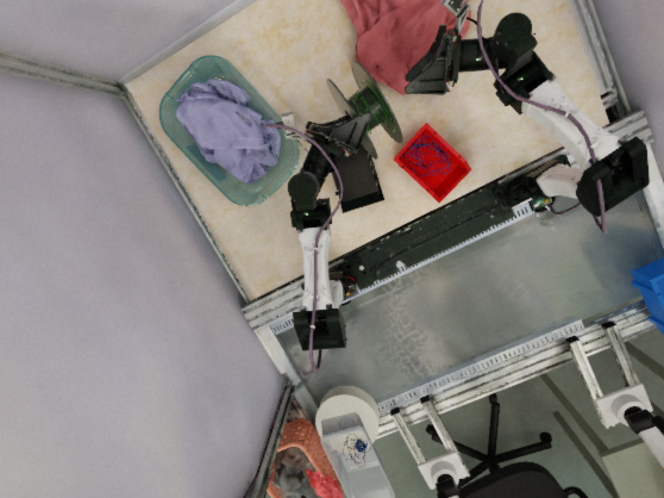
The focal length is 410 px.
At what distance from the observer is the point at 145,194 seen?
108.9 cm

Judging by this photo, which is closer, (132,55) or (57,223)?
(57,223)

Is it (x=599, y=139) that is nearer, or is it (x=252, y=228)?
(x=599, y=139)

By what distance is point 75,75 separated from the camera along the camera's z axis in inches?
39.19

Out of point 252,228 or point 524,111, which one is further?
point 252,228

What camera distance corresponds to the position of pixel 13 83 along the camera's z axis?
0.826m

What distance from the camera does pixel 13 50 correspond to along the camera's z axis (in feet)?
2.657

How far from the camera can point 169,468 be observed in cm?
72.4

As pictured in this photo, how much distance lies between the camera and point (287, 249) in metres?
1.222

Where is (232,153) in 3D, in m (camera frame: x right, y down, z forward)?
(-0.267, -0.256, 1.094)

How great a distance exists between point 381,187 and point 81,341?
812 mm

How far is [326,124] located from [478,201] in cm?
52.0

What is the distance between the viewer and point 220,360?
104.5 centimetres

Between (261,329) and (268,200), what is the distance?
41.3 cm

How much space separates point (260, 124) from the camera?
1097mm

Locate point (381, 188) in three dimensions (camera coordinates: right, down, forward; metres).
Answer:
(0.139, -0.169, 1.161)

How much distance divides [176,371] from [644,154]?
963 mm
